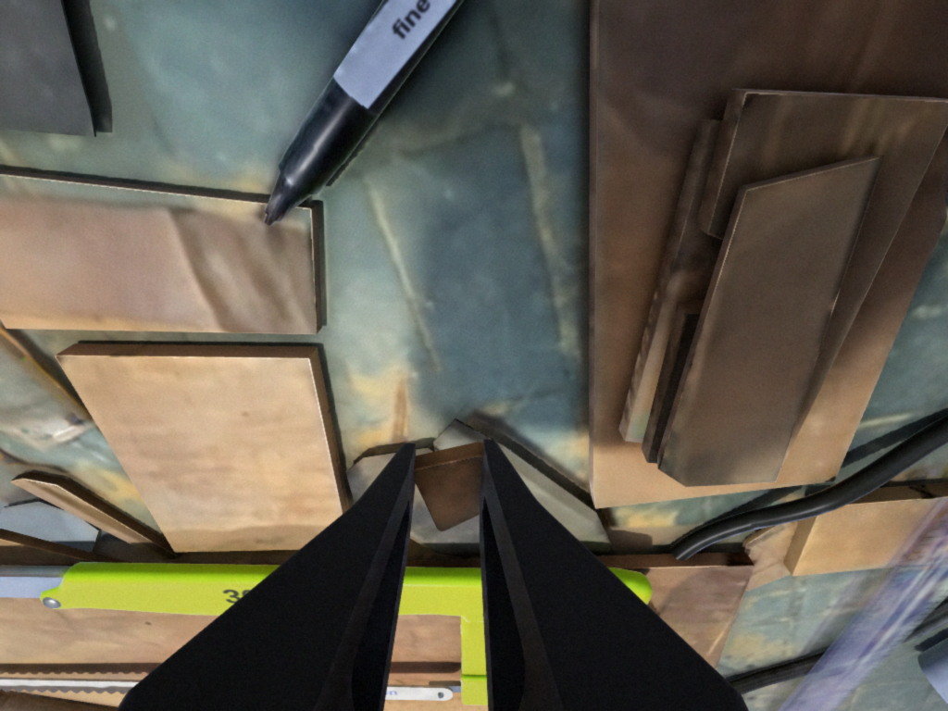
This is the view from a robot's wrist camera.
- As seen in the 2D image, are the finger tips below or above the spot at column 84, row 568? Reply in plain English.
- The finger tips appear above the spot at column 84, row 568 in the 2D image.
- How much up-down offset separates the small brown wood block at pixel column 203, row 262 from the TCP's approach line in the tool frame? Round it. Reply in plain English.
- To bring the jaws onto the small brown wood block at pixel column 203, row 262 vertically in the wrist view, the gripper should travel 5cm up.
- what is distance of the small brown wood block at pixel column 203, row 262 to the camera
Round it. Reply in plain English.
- The image puts the small brown wood block at pixel column 203, row 262 at a depth of 12cm.
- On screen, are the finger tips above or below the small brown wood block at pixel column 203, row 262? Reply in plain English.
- The finger tips appear below the small brown wood block at pixel column 203, row 262 in the shot.
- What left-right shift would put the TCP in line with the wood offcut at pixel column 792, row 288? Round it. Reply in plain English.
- To be in line with the wood offcut at pixel column 792, row 288, the fingertips should slide 8cm right.
